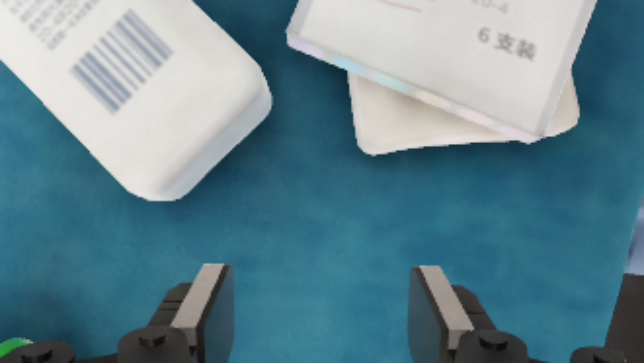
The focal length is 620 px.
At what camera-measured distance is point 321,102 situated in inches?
9.74

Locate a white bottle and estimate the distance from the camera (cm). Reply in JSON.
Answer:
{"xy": [170, 90], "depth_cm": 20.4}

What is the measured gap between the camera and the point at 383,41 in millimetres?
212

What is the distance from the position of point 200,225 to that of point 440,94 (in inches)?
4.09

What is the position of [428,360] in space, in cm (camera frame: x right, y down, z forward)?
(2.3, 3.8, 13.2)

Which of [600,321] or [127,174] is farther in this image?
[600,321]

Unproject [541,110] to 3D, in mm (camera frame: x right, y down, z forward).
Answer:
(74, -24, 211)

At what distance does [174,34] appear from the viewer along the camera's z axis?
0.675ft

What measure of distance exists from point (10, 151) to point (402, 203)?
15.5 cm

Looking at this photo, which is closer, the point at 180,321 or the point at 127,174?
the point at 180,321

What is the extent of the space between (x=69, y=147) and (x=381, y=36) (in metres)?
0.129

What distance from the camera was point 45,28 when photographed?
0.205 metres

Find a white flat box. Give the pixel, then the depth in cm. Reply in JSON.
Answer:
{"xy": [383, 116], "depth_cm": 22.6}

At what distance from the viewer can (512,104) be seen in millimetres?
211

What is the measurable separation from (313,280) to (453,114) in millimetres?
82

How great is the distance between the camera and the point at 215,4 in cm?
25.0

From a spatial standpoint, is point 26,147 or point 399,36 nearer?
point 399,36

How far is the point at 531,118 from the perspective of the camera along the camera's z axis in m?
0.211

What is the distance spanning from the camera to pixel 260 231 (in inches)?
9.57
